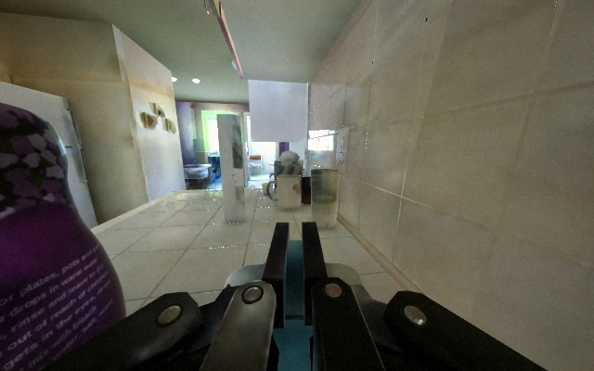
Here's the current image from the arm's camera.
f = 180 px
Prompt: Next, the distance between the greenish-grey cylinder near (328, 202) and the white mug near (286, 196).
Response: The distance is about 16.8 centimeters.

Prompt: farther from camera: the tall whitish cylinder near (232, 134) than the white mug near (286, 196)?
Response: No

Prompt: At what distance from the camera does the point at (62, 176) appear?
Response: The camera is 10.4 centimeters from the point at (62, 176).

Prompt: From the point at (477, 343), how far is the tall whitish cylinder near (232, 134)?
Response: About 45.0 centimeters apart.

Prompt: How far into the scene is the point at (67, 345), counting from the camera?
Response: 10.5 centimeters from the camera.

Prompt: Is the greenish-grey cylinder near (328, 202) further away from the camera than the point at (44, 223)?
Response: Yes

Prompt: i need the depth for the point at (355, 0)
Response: Roughly 35.7 centimeters from the viewpoint.

